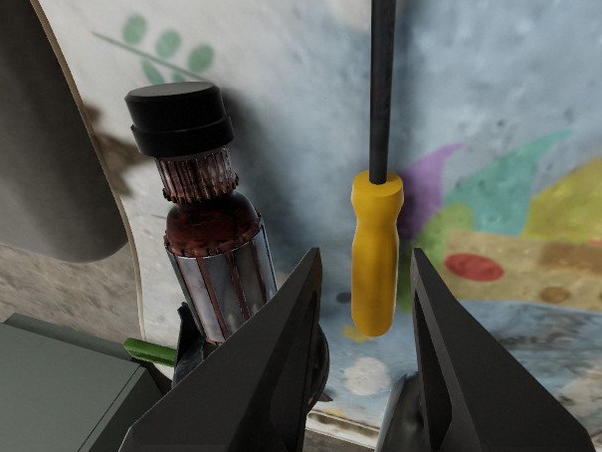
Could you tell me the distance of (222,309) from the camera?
139 millimetres

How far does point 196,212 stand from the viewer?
12.7 cm

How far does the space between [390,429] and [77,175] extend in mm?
303

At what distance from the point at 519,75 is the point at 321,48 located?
5.8 cm

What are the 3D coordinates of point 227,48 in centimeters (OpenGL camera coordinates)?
(-2.1, 5.6, -11.2)

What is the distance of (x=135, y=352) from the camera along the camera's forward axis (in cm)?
32.4

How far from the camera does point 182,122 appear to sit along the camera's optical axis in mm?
107

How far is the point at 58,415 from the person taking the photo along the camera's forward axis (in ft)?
3.282

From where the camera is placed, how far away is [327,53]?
100mm

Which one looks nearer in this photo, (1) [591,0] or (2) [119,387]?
(1) [591,0]

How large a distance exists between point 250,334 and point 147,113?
0.068 metres

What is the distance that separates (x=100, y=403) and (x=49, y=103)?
3.145 ft

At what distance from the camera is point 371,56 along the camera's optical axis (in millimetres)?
87

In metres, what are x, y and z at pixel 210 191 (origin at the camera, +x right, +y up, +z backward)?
(-0.027, 0.012, -0.121)

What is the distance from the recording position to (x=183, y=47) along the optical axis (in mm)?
118

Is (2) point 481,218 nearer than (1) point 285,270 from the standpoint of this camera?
Yes

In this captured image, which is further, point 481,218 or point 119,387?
point 119,387
